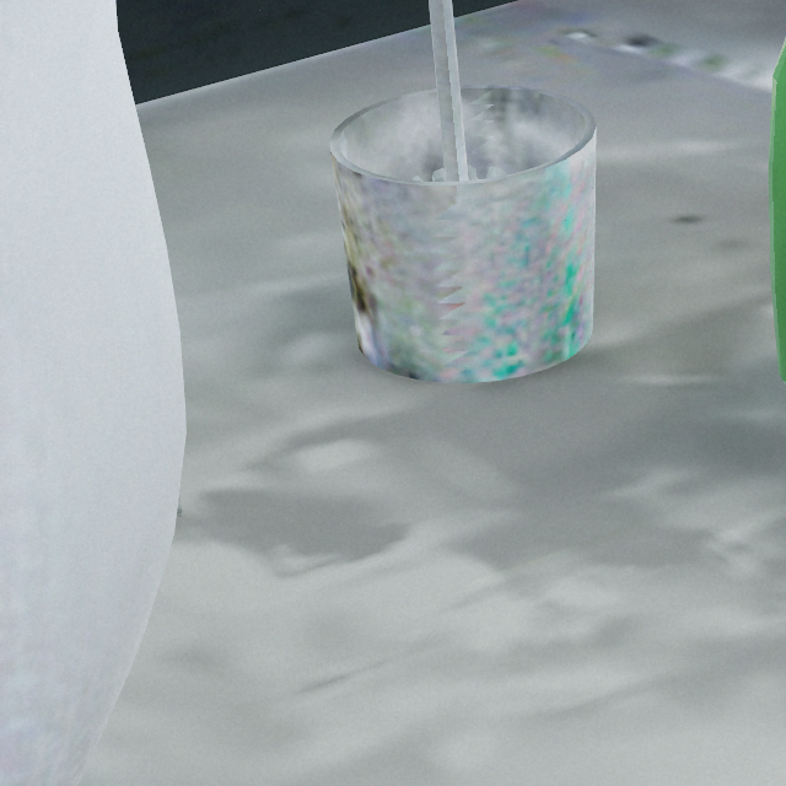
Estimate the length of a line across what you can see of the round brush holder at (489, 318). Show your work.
Real size ≈ 10.9 cm
Edges: (344, 248), (595, 219)
Size in pixels = √((595 − 344)² + (248 − 219)²) = 253 px
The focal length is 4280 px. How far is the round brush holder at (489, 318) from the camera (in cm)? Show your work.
Distance from the camera = focal length × real size / size in pixels = 4280 × 10.9 / 253 = 184.4 cm
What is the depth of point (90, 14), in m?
1.300
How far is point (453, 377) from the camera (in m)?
1.846
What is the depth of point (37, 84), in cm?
126.5
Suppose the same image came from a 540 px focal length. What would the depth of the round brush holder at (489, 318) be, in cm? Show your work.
Distance from the camera = focal length × real size / size in pixels = 540 × 10.9 / 253 = 23.3 cm
